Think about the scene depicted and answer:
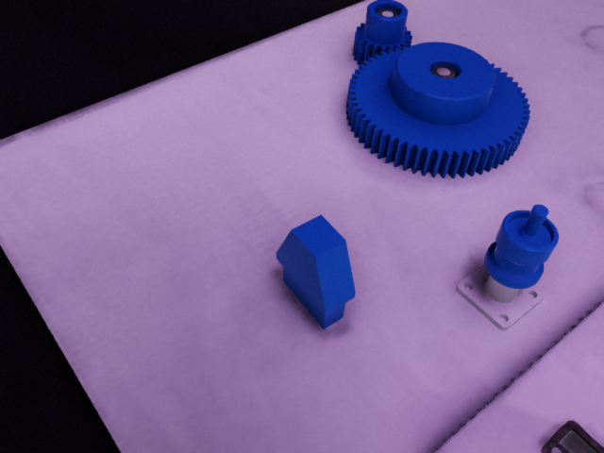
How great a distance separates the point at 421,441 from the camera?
134 mm

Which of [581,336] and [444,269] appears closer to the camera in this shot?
[581,336]

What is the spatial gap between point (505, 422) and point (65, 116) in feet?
0.551

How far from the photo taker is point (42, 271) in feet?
0.526

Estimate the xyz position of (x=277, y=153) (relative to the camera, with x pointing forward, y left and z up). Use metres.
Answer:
(0.195, 0.008, 0.024)

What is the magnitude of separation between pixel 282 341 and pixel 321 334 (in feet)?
0.033

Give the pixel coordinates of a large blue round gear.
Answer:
(440, 130)

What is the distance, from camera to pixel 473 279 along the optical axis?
0.531 ft

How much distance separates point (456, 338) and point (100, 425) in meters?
0.090

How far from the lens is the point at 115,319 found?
15.1cm

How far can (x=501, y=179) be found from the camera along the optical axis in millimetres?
191

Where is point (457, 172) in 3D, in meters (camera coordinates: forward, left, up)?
(0.192, -0.051, 0.018)

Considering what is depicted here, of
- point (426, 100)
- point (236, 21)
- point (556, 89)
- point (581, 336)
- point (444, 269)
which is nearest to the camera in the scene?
point (581, 336)

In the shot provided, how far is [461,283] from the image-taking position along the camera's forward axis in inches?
6.33

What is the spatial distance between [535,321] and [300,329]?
62mm

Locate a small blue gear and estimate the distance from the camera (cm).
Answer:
(371,31), 22.1 cm

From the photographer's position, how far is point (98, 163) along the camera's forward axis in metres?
0.189

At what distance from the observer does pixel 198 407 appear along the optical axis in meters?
0.137

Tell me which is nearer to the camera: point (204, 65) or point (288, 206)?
point (288, 206)
